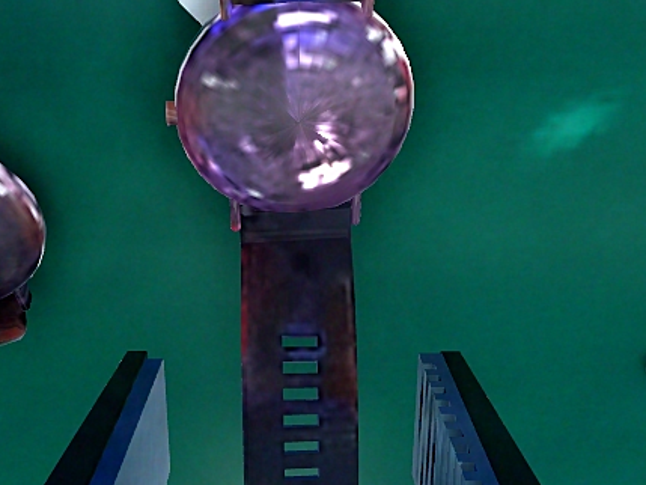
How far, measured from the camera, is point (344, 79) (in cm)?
12.9

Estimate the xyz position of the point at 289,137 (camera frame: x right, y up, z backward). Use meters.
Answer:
(-0.006, 0.019, -0.134)

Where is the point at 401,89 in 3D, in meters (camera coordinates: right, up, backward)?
(0.014, 0.028, -0.134)

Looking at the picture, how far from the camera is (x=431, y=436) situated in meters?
0.113

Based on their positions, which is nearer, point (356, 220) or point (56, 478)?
point (56, 478)

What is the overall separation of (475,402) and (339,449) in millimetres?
38

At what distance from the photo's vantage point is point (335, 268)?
147mm

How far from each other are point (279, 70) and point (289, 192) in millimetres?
25

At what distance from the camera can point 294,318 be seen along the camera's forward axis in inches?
5.58

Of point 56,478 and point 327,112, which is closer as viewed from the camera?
point 56,478

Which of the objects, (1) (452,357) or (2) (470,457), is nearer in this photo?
(2) (470,457)

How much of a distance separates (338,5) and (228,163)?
35mm

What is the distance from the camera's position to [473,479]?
3.57 inches

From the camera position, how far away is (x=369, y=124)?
0.135m

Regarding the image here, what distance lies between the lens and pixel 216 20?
12.5 cm

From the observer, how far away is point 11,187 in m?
0.144

